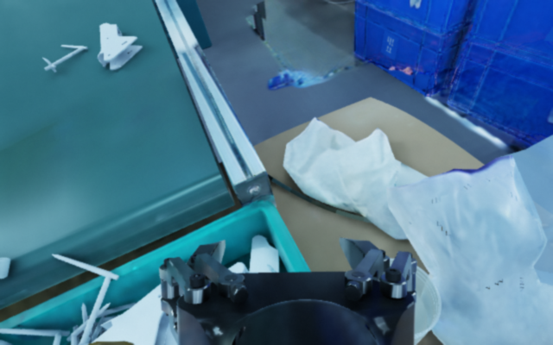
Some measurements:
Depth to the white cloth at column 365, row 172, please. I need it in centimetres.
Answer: about 39.4 cm
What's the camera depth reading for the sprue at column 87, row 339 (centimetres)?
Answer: about 30.5 cm
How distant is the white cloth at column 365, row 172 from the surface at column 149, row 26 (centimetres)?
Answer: about 51.8 cm
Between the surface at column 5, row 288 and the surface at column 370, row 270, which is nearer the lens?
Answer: the surface at column 370, row 270
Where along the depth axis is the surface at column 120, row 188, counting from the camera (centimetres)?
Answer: about 34.3 cm
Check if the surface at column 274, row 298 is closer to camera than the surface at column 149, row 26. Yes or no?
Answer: yes
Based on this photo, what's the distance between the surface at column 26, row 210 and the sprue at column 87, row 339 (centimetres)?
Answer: about 16.9 cm
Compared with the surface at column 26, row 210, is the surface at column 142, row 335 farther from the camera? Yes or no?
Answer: no
